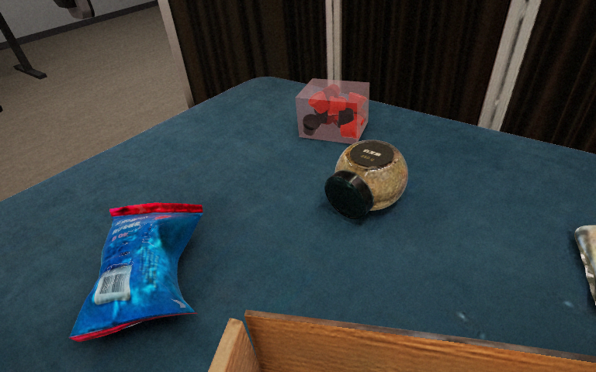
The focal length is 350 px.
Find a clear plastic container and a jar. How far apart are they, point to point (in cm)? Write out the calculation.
Clear plastic container: pixel (347, 102), depth: about 56.8 cm
Jar: pixel (382, 157), depth: about 45.3 cm
Offset across the image: about 10.3 cm
Depth offset = 56.8 - 45.3 = 11.5 cm
Straight-line distance = sqrt(offset across the image^2 + depth offset^2) = sqrt(10.3^2 + 11.5^2) = 15.4 cm
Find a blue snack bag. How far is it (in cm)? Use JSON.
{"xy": [150, 285], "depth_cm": 35.4}
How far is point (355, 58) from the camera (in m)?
1.08
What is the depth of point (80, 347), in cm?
36.2
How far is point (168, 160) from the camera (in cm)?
62.9
